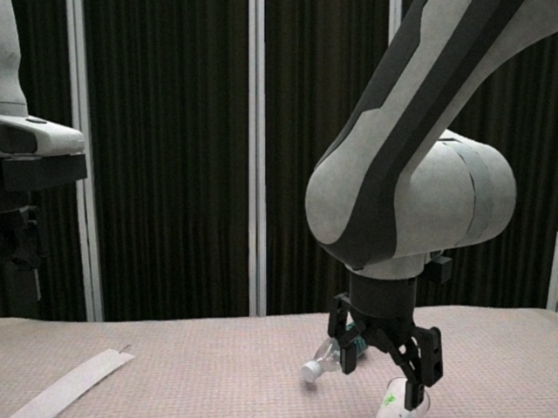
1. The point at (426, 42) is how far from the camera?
22.2 centimeters
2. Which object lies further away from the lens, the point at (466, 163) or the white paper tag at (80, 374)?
the white paper tag at (80, 374)
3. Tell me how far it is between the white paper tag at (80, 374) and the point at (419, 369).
60.2 centimeters
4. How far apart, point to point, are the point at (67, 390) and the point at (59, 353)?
14.4 centimeters
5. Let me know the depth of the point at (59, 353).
79.5 centimeters
